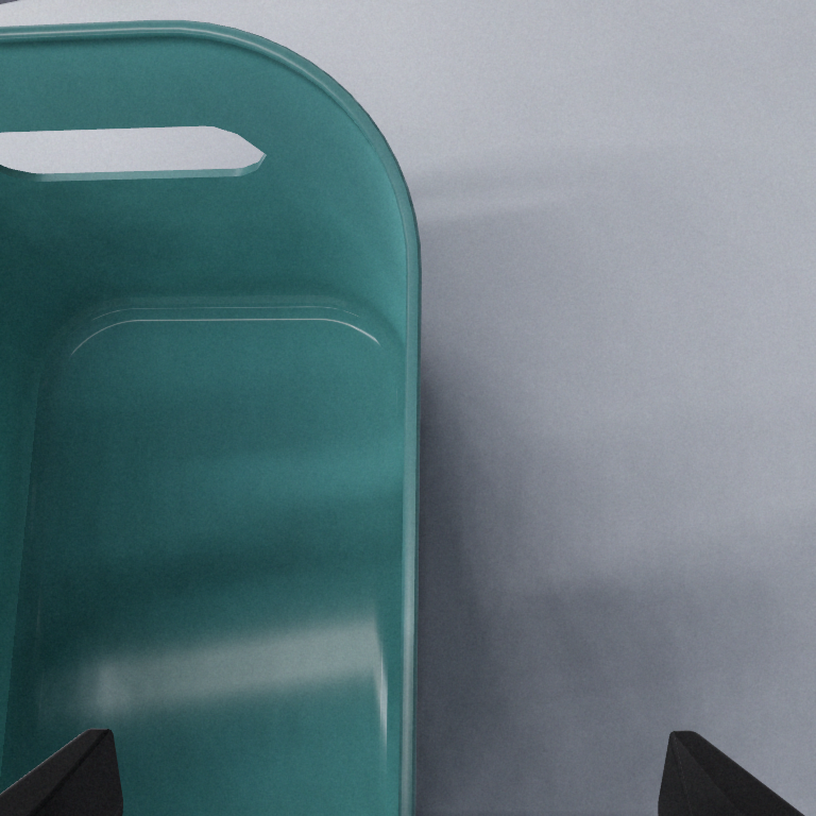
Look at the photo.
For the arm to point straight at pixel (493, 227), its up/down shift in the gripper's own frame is 1.0 in up.
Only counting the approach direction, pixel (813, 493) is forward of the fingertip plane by 6.8 in.
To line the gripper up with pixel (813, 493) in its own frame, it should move 5.7 in right and 2.1 in down.
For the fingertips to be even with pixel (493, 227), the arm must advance 9.4 in.
